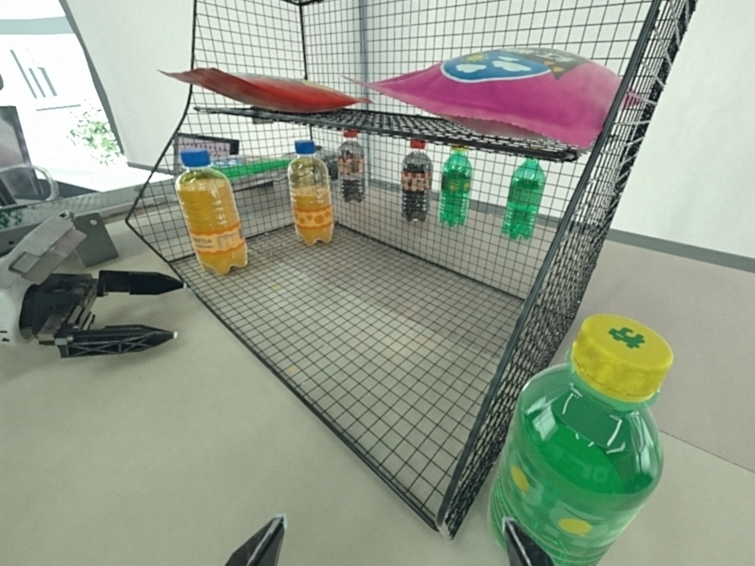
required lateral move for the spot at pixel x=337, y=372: Left.
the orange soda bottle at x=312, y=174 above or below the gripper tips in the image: Above.
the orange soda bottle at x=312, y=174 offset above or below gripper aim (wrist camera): 13.1 cm up.
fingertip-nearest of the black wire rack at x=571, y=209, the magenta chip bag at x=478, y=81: The black wire rack.
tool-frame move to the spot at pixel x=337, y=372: 6.4 cm left / 5.7 cm down / 17.7 cm forward.
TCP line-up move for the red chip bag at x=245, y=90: 16.7 cm left / 21.0 cm up.
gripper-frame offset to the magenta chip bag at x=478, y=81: 4.2 cm right / 16.6 cm up / 10.1 cm forward.
